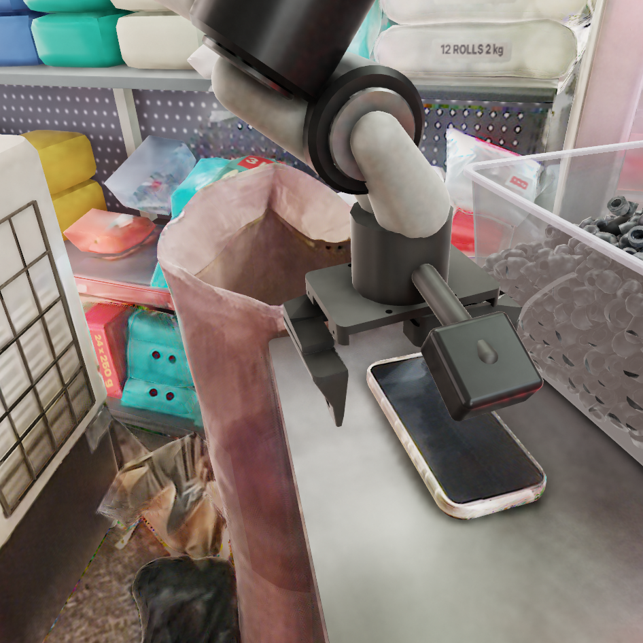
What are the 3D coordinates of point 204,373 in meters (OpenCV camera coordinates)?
(-0.134, 0.059, 0.627)

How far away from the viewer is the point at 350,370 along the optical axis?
1.571 feet

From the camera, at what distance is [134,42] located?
0.97 meters

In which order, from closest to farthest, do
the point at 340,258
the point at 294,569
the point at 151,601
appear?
the point at 294,569 → the point at 340,258 → the point at 151,601

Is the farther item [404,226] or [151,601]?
[151,601]

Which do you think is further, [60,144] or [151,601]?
[60,144]

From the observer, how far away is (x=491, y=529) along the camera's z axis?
341mm

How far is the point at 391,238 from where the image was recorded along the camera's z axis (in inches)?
11.31

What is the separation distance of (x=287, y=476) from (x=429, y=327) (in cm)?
37.5

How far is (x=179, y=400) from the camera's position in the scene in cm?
127.8

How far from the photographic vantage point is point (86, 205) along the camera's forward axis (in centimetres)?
136.9

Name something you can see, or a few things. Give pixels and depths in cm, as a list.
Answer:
- paper roll pack (453,48): 78.9 cm
- phone (501,471): 36.3 cm
- crumpled brown wrapper (162,488): 109.6 cm

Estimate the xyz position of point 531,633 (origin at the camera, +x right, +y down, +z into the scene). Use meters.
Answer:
(0.109, 0.162, 0.288)

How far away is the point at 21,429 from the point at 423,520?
703 millimetres

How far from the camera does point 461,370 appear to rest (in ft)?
0.82

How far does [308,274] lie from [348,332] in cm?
6.2

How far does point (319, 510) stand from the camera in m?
0.36

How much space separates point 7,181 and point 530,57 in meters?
0.74
